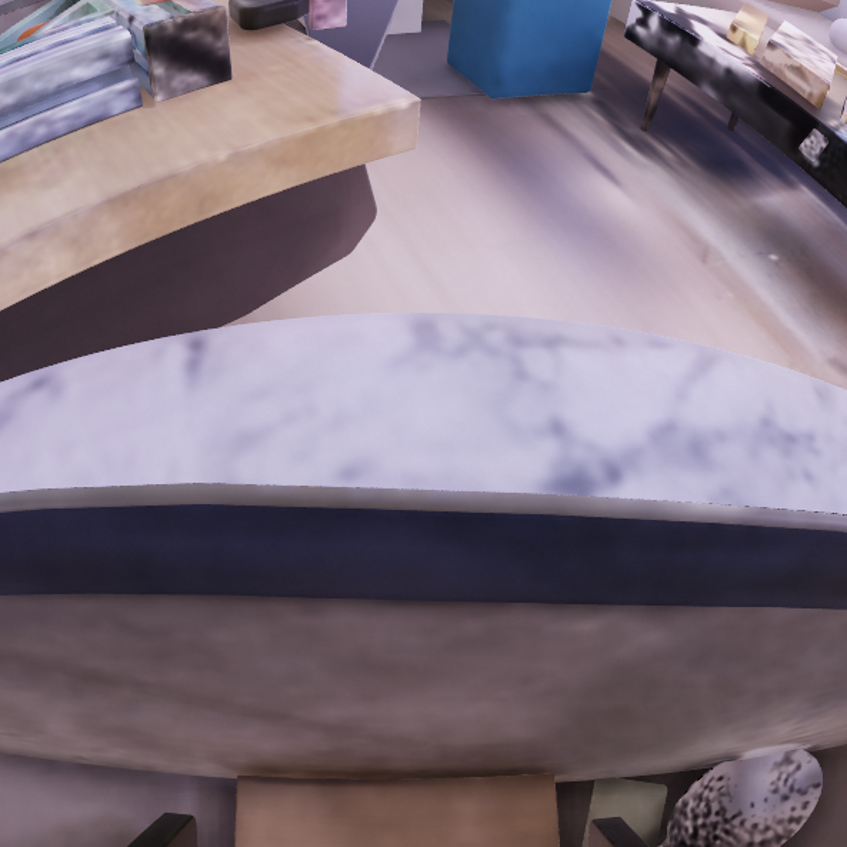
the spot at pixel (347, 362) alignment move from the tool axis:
0.018 meters left, 0.140 meters up
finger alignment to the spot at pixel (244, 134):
0.060 meters left, 0.232 meters up
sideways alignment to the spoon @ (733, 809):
0.093 meters right
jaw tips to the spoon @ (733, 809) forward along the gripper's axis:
0.014 meters
